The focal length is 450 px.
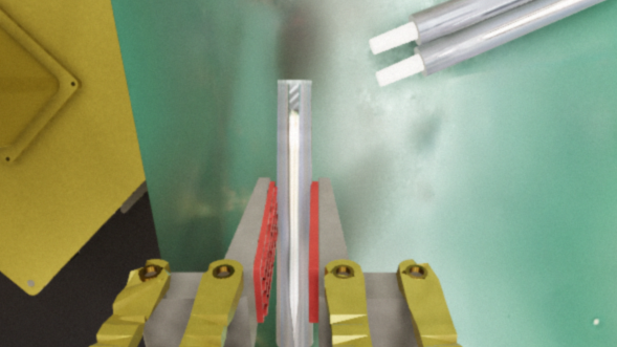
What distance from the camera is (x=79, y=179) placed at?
2.367ft

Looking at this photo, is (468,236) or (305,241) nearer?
(305,241)

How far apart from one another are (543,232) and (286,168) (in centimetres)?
16.8

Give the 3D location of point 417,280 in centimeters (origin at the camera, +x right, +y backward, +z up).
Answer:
(2.9, -11.7, -2.8)

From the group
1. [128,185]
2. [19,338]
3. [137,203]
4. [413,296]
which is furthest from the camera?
[19,338]

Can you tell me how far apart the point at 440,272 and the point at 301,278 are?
114 mm

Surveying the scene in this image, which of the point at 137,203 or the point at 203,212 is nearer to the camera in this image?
the point at 203,212

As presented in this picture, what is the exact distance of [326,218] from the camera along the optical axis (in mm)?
153

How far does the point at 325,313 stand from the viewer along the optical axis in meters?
0.121

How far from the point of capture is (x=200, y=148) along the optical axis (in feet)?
0.814

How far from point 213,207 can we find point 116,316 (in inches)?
5.75

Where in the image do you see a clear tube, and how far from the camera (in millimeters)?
(464, 15), 217 millimeters

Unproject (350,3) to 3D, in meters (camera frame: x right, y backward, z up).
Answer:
(0.022, -0.231, 0.087)

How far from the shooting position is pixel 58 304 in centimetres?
107.7

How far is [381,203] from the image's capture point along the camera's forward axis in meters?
0.253

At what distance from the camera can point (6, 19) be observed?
2.172 ft

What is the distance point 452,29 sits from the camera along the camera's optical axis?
222 millimetres

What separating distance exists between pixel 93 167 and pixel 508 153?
25.63 inches
